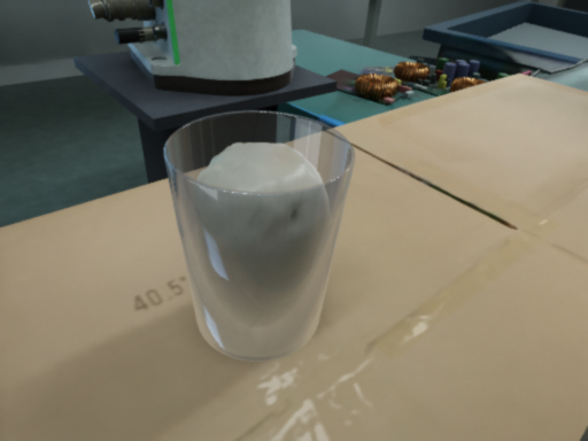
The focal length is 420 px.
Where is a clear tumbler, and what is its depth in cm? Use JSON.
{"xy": [261, 294], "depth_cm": 15.8}
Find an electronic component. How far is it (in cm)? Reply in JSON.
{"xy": [380, 94], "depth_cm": 85.0}
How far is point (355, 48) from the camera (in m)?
1.246
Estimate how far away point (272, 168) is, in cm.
15.4
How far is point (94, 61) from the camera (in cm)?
49.8
